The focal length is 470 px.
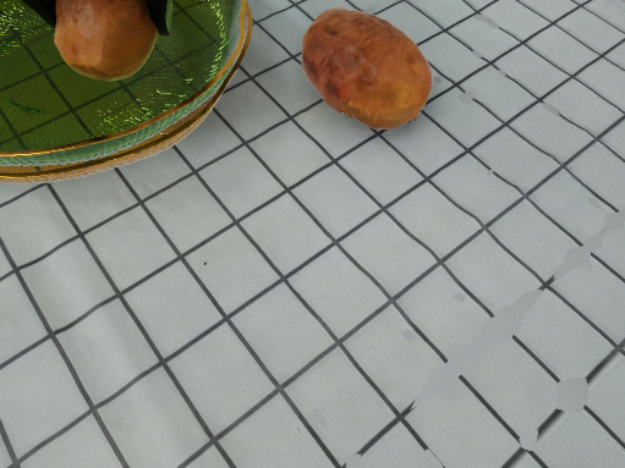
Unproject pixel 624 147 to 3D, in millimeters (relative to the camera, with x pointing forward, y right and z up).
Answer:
(335, 214, 60)

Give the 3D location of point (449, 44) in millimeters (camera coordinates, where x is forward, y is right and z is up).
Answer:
(377, 107, 149)

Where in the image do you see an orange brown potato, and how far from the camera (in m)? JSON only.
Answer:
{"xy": [366, 56], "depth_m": 0.284}

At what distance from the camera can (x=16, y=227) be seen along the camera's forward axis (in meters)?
0.273

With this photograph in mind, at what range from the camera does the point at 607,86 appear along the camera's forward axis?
14.35 inches

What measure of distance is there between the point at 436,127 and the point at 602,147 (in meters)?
0.113

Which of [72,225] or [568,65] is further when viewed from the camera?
[568,65]

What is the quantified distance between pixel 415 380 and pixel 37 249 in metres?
0.224

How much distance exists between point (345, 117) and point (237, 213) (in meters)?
0.107

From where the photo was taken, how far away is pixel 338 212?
0.294m

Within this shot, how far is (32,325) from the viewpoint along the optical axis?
24.3cm

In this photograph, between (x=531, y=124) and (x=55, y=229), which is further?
(x=531, y=124)

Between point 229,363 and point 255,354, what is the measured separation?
0.014 m

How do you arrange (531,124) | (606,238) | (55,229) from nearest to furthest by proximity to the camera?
1. (55,229)
2. (606,238)
3. (531,124)

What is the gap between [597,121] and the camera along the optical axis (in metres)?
0.345

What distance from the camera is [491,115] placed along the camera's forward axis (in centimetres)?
34.3

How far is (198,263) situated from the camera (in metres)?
0.270

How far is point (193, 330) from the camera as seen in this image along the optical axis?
250 millimetres
